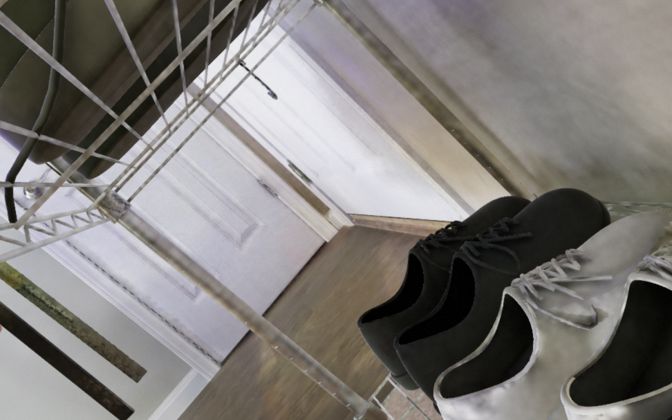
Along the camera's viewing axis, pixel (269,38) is 112.2cm out.
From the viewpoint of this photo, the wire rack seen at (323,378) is 72.6cm away.
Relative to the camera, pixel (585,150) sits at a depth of 65.6cm.
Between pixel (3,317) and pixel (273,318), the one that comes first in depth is pixel (3,317).
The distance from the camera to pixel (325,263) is 200.4cm.
